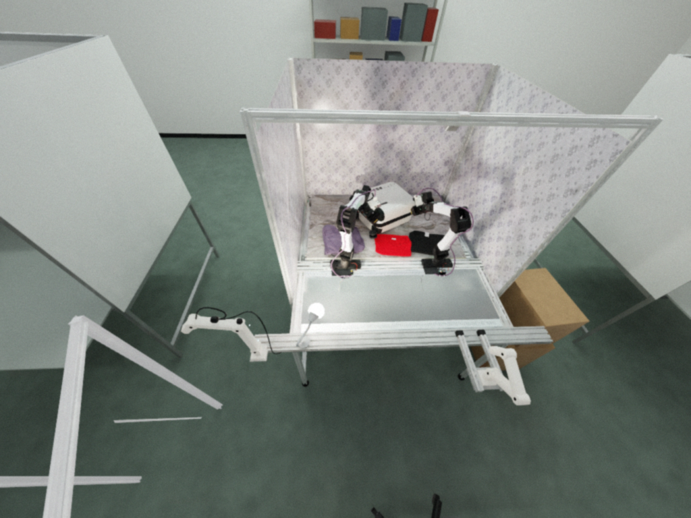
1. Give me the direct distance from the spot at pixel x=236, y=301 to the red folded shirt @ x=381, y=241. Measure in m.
I get 1.47 m.
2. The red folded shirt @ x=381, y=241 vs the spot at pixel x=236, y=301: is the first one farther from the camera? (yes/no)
no
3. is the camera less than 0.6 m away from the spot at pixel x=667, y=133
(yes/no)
no
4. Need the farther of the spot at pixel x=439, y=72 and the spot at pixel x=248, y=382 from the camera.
My answer is the spot at pixel x=248, y=382.
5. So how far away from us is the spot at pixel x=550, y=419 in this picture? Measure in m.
I'd estimate 1.80 m.
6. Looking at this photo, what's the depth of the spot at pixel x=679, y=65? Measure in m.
The spot at pixel x=679, y=65 sits about 1.49 m away.
